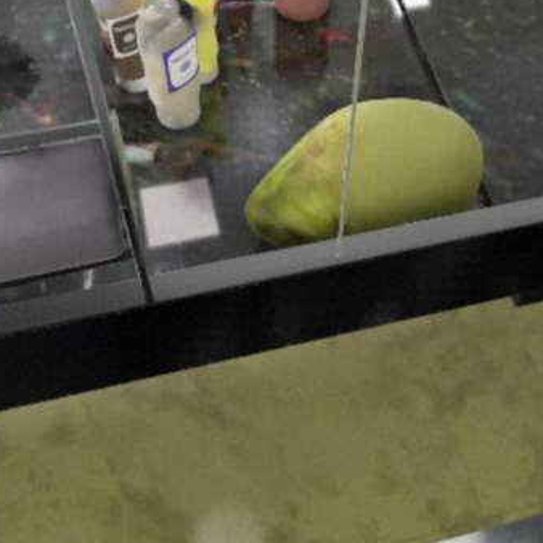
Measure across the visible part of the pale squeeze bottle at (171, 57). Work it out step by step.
Real size ≈ 6.0 cm
Opposite edges: (141, 61), (197, 55)
Apparent size = √((197 - 141)² + (61 - 55)²) = 56 px
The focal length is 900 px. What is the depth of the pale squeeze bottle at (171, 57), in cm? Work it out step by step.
Distance = focal length · real size / apparent size = 900 · 6.0 / 56 = 96.4 cm
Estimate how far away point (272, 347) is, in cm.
84.7
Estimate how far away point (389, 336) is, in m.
1.921
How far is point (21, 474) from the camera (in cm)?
171.0
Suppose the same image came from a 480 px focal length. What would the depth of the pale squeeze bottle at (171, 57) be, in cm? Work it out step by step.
Distance = focal length · real size / apparent size = 480 · 6.0 / 56 = 51.4 cm
